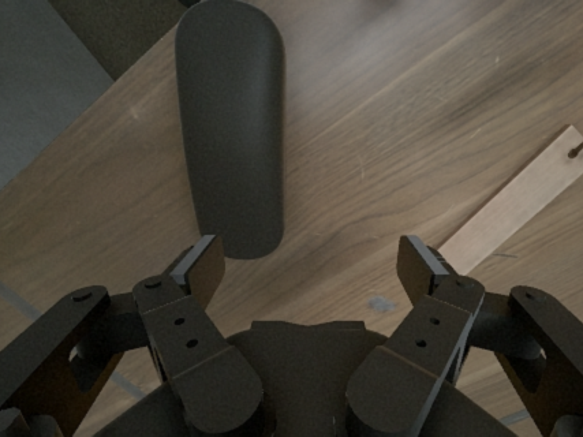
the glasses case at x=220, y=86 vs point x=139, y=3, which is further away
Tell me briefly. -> It would be point x=139, y=3.
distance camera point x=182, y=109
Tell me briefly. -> It's roughly 0.167 metres from the lens.
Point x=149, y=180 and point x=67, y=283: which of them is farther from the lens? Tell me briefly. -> That's point x=67, y=283.
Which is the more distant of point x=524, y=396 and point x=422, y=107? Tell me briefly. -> Point x=422, y=107 is further away.
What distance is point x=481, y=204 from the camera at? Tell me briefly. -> Around 0.206 metres.
